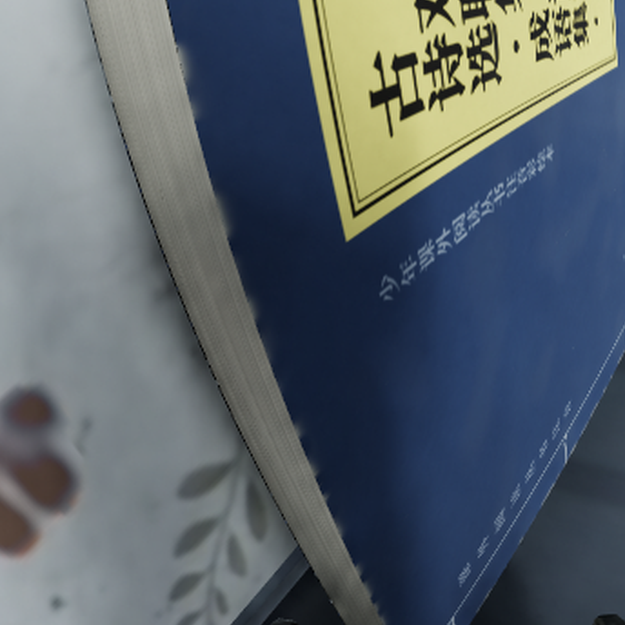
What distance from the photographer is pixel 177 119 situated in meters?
0.041

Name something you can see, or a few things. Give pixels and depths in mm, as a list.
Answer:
- dark blue book [289,37]: 44 mm

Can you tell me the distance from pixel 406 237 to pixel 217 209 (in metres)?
0.025

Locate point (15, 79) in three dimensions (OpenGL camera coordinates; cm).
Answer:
(-2.5, 1.8, -4.0)

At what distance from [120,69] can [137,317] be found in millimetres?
22

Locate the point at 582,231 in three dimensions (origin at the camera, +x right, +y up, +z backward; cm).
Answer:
(5.3, 1.6, -10.5)

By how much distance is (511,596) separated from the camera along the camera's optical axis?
128 mm

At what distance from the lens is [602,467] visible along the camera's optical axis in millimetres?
149

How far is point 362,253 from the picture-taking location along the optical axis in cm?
5.7

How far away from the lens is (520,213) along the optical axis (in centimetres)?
8.2

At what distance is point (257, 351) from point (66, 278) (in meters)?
0.018

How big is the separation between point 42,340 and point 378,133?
37 millimetres

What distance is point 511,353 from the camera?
0.088 meters

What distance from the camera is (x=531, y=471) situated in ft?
0.351

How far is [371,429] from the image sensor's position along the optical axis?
63mm
